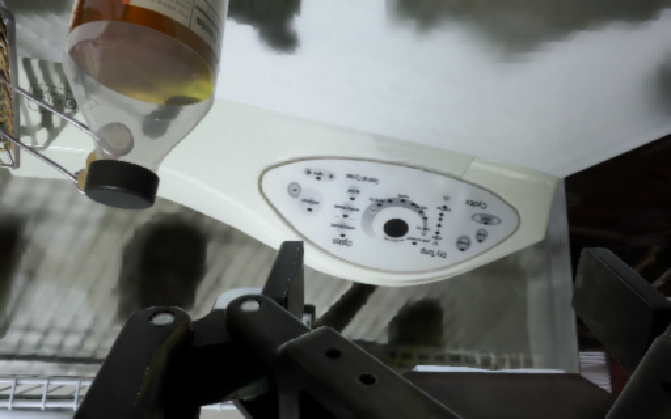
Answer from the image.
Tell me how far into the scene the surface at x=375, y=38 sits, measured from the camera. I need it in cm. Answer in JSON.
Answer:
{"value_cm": 40.3}
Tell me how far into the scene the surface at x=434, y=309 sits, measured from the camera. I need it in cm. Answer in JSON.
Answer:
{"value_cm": 93.1}
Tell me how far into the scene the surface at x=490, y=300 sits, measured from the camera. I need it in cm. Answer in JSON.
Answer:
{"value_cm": 97.5}
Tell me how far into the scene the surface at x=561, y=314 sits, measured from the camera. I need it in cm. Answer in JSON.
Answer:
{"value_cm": 99.9}
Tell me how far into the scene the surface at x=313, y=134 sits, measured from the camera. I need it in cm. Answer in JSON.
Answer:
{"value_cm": 55.1}
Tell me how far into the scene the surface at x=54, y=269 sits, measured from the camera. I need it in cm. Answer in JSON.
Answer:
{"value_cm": 74.9}
